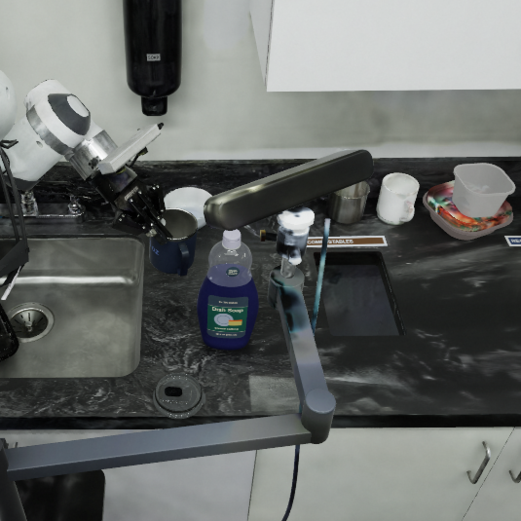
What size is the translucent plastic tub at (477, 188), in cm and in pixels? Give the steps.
Real size: about 12.2 cm
Edges: (483, 162), (483, 217)
Apparent size = 217 - 162 = 55 px
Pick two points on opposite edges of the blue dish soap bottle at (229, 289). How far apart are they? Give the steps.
Real size: about 9.9 cm
Edges: (199, 289), (256, 289)
Apparent size = 256 - 199 = 57 px
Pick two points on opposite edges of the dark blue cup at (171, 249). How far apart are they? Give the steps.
Real size: about 12.9 cm
Edges: (169, 273), (177, 207)
Apparent size = sqrt((177 - 169)^2 + (273 - 207)^2) = 66 px
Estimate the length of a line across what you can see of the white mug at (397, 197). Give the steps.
Real size: about 11.6 cm
Edges: (392, 224), (402, 173)
Apparent size = sqrt((402 - 392)^2 + (224 - 173)^2) = 52 px
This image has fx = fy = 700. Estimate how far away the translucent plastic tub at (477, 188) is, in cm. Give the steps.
Distance = focal length * real size / apparent size = 700 * 12.2 / 55 = 155.3 cm
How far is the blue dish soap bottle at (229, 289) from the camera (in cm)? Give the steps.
Distance = focal length * real size / apparent size = 700 * 9.9 / 57 = 121.6 cm
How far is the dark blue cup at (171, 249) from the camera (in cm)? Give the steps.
Distance = focal length * real size / apparent size = 700 * 12.9 / 66 = 136.8 cm
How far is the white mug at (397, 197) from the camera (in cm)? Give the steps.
Distance = focal length * real size / apparent size = 700 * 11.6 / 52 = 156.2 cm
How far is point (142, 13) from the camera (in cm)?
124.0
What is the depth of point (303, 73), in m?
1.085
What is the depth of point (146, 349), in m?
1.324
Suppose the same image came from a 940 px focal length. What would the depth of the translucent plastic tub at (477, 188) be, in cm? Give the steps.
Distance = focal length * real size / apparent size = 940 * 12.2 / 55 = 208.5 cm
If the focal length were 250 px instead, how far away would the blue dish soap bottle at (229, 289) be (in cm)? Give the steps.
Distance = focal length * real size / apparent size = 250 * 9.9 / 57 = 43.4 cm
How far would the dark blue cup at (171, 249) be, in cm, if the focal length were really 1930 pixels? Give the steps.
Distance = focal length * real size / apparent size = 1930 * 12.9 / 66 = 377.2 cm
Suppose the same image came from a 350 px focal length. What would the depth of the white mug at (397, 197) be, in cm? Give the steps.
Distance = focal length * real size / apparent size = 350 * 11.6 / 52 = 78.1 cm
